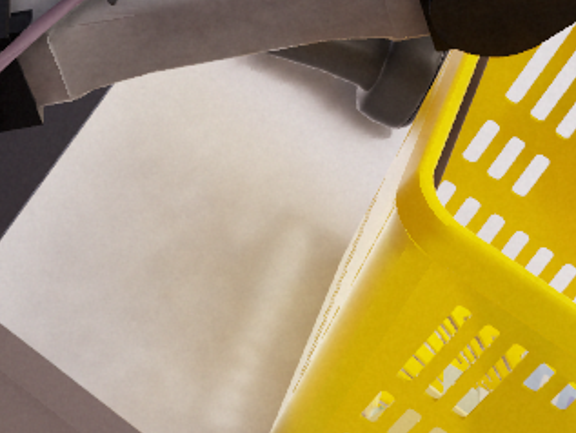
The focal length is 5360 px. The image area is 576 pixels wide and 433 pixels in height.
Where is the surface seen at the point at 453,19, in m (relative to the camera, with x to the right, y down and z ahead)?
(0.078, -0.092, 2.515)

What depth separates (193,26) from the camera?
2544mm

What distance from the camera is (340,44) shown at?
2887 millimetres

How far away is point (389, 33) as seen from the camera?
2.542 metres

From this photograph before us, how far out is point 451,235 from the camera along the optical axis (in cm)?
253.0

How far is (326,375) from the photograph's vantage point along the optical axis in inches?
104.11

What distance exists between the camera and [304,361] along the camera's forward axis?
2.729 metres

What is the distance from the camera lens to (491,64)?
279.3 centimetres

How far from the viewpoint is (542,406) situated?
259.5cm

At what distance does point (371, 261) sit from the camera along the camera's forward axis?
259.1cm
